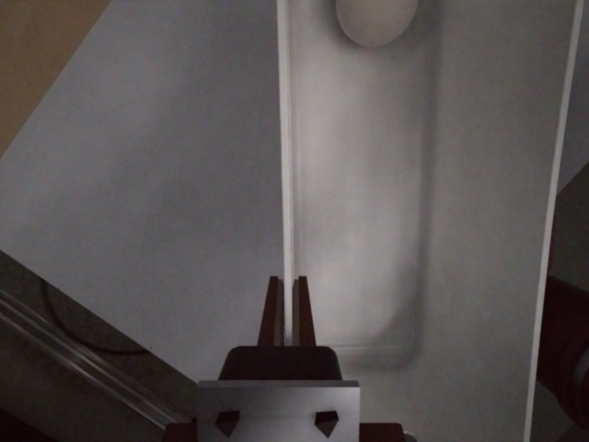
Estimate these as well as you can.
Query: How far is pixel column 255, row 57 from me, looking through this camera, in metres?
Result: Roughly 0.346 m.
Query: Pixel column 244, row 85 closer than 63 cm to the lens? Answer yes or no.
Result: Yes.
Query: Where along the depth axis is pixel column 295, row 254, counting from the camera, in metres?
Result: Roughly 0.208 m.
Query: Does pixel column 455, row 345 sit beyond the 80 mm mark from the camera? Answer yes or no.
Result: Yes.
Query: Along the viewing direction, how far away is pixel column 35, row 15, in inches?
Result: Roughly 13.6 in.
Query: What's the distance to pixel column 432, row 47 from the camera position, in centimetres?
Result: Roughly 19.2 cm.
